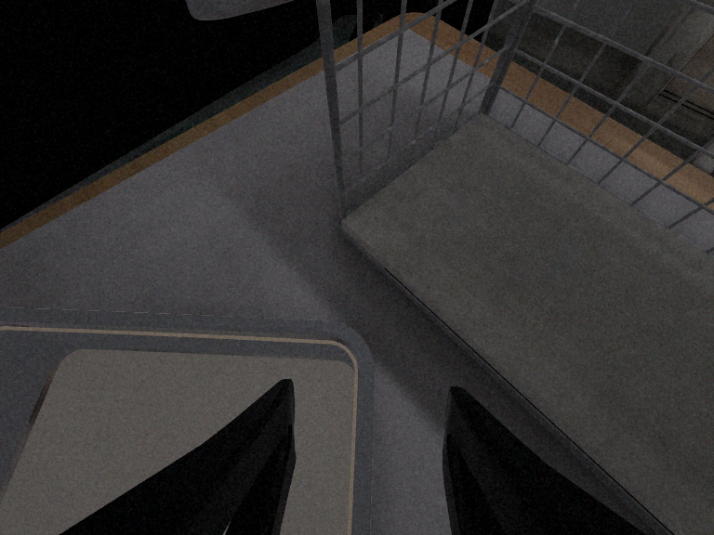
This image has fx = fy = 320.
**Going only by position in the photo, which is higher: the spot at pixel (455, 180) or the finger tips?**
the spot at pixel (455, 180)

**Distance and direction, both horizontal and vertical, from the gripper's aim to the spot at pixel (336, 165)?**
left: 1.9 centimetres / up: 5.6 centimetres

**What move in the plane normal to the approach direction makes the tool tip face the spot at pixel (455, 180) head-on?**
right: 5.8 centimetres / up: 4.2 centimetres

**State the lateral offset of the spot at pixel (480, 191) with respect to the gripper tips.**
right: 7.4 centimetres

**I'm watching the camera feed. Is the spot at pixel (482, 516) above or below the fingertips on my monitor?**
below

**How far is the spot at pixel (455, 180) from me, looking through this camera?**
about 22.3 centimetres

